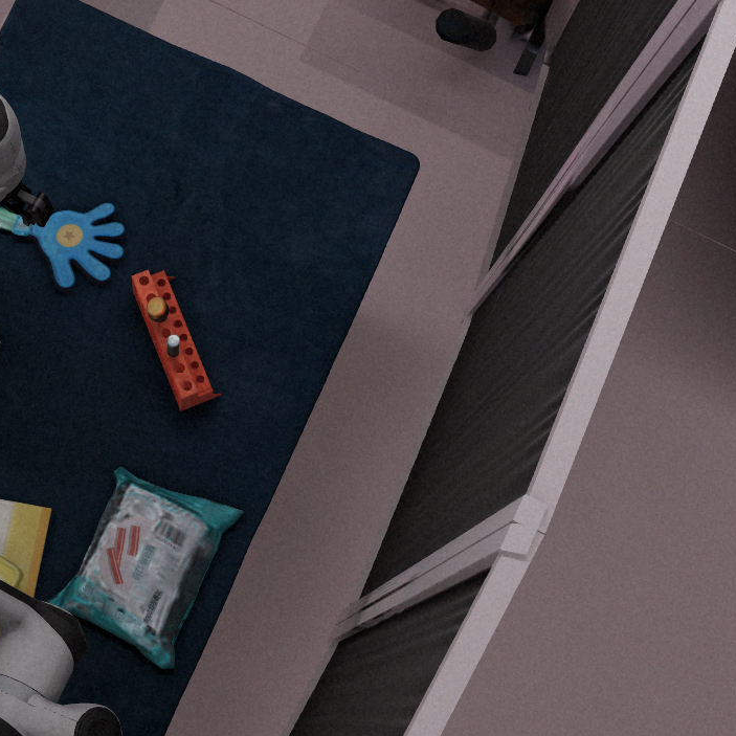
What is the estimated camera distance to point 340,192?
2.841 meters

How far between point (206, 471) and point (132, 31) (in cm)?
62.0

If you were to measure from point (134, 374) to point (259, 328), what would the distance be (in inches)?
7.07

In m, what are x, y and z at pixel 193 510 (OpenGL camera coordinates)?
(-0.231, -0.188, -2.718)

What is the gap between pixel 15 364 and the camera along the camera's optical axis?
2.759 m

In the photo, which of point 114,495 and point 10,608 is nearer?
point 10,608

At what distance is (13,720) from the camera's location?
7.705 ft

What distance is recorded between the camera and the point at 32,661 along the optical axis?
2.379 metres

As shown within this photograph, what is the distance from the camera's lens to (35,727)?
2.353 metres

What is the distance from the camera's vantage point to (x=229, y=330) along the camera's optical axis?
279.5 centimetres

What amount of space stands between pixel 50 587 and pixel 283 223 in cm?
58.5

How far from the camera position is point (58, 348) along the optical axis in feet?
9.083

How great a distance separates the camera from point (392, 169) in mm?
2854

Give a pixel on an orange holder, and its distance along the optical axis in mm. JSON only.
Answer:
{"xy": [184, 389], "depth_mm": 2772}

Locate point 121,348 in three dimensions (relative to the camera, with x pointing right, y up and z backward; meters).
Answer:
(-0.332, 0.027, -2.777)

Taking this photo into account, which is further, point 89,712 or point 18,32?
point 18,32

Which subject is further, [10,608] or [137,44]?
[137,44]

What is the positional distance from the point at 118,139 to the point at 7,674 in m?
0.810
